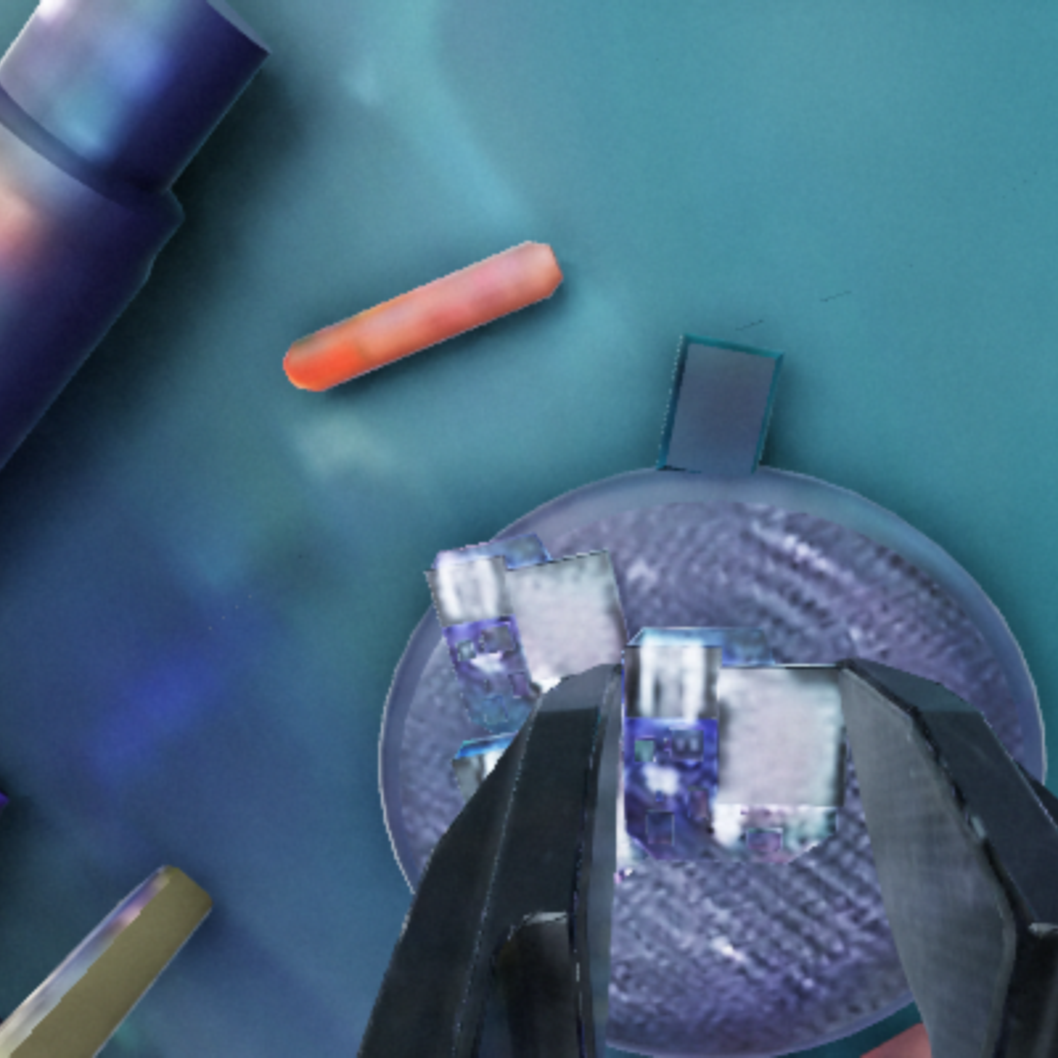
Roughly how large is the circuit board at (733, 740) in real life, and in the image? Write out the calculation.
Physical size ~ 3.5 cm
Opposite edges: (733, 627), (733, 861)
Apparent size = 861 - 627 = 234 px
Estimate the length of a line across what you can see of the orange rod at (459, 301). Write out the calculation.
Physical size ~ 4.7 cm
Opposite edges: (288, 376), (557, 260)
Apparent size = sqrt((557 - 288)**2 + (376 - 260)**2) = 293 px
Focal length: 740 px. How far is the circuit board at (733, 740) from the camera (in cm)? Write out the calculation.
Distance = focal length * physical size / apparent size = 740 * 3.5 / 234 = 11.1 cm
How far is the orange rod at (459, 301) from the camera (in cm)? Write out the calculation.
Distance = focal length * physical size / apparent size = 740 * 4.7 / 293 = 11.9 cm
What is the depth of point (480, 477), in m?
0.132
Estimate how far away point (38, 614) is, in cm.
14.2
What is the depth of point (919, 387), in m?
0.125
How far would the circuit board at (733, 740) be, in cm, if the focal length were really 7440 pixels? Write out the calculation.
Distance = focal length * physical size / apparent size = 7440 * 3.5 / 234 = 111.3 cm
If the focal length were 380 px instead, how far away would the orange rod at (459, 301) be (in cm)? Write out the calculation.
Distance = focal length * physical size / apparent size = 380 * 4.7 / 293 = 6.1 cm
